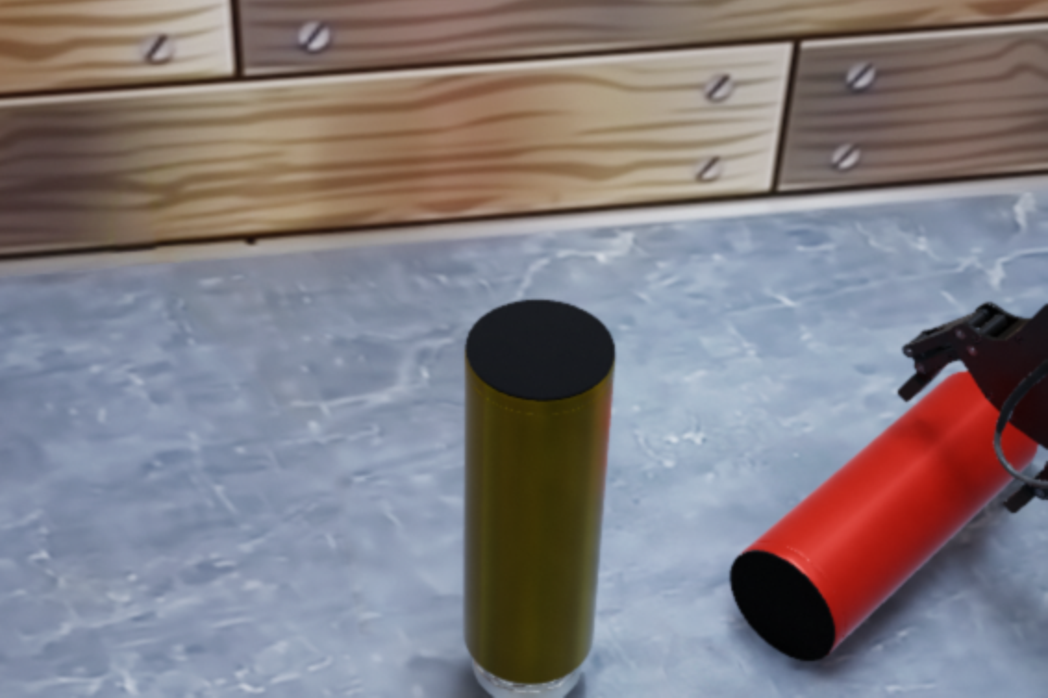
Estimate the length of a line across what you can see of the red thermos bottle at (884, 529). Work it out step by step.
Real size ≈ 6.4 cm
Opposite edges: (836, 472), (918, 568)
Size in pixels = √((918 − 836)² + (568 − 472)²) = 126 px
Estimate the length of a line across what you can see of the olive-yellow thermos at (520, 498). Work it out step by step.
Real size ≈ 6.5 cm
Opposite edges: (463, 498), (603, 499)
Size in pixels = √((603 − 463)² + (499 − 498)²) = 140 px
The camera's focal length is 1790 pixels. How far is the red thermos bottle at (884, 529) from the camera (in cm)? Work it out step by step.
Depth = focal length × real size / size in pixels = 1790 × 6.4 / 126 = 90.9 cm
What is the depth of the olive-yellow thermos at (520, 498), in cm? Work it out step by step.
Depth = focal length × real size / size in pixels = 1790 × 6.5 / 140 = 83.1 cm
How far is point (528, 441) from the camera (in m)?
0.77
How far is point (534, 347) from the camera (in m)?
0.78
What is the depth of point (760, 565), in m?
0.91
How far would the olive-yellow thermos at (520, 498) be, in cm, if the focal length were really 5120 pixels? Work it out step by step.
Depth = focal length × real size / size in pixels = 5120 × 6.5 / 140 = 237.7 cm
